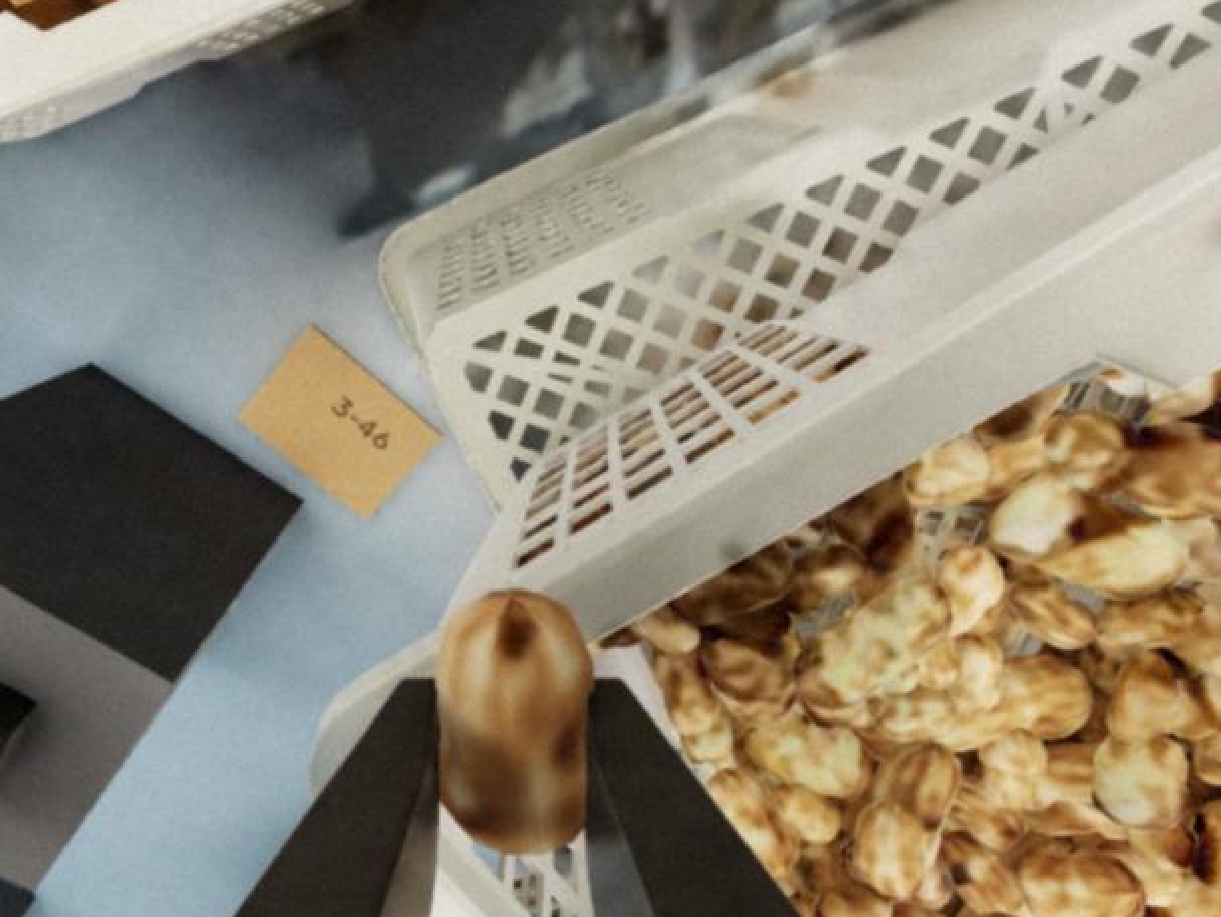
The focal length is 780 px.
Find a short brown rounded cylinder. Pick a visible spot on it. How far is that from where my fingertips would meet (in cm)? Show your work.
Where the fingertips would meet: at (508, 712), depth ≈ 8.9 cm
Short brown rounded cylinder: at (500, 672), depth ≈ 7.7 cm
Ahead = object depth − fingertip depth = 7.7 − 8.9 = -1.2 cm
Right of the fingertips ≈ -0.1 cm
Down from the fingertips ≈ -0.7 cm
Straight-line distance = √(ahead² + right² + down²) = √((-1.2)² + (-0.1)² + (-0.7)²) = 1.4 cm
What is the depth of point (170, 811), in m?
0.575
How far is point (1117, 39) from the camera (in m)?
0.227
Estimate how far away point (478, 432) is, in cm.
27.8
